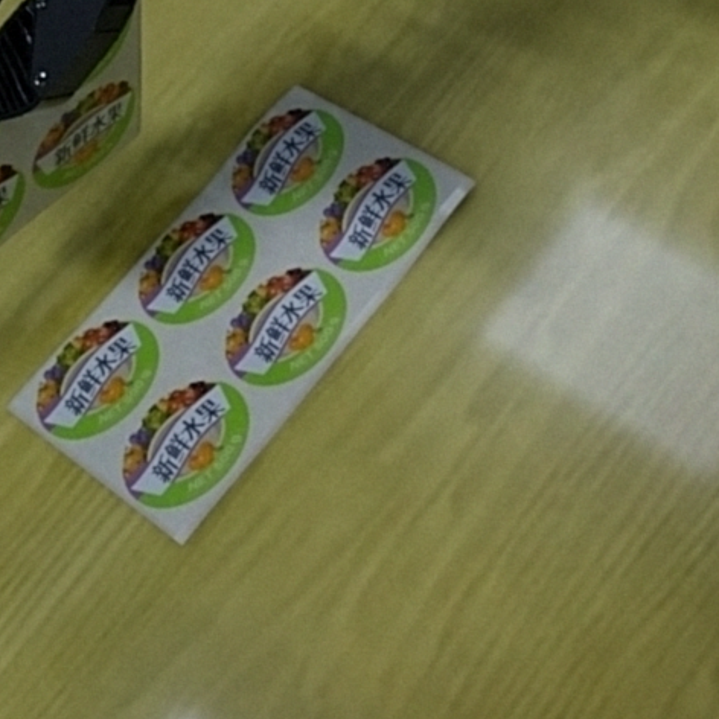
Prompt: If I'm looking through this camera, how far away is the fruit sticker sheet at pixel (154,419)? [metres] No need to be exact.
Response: about 0.45m

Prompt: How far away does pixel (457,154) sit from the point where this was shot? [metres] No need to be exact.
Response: about 0.51m

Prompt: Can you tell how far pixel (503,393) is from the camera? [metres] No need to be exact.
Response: about 0.45m

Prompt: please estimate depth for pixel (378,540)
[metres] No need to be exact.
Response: about 0.43m

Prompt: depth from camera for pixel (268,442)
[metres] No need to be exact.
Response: about 0.45m

